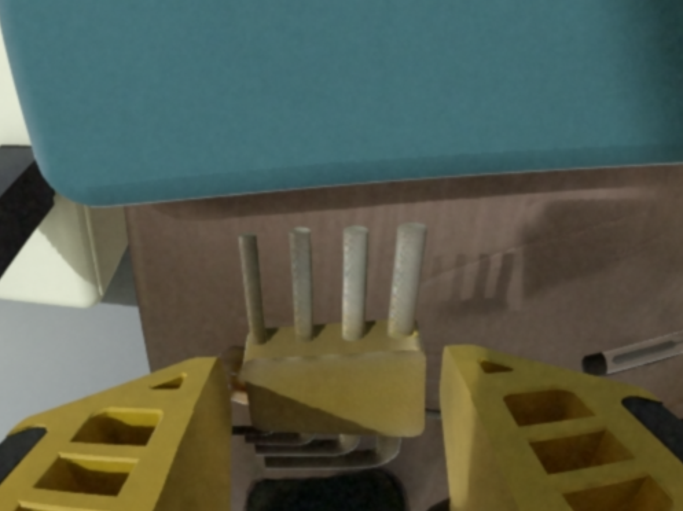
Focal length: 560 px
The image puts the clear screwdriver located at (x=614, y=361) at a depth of 0.203 m.
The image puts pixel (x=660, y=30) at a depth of 0.105 m.
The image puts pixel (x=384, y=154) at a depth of 0.121 m.
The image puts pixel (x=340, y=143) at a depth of 0.120 m.
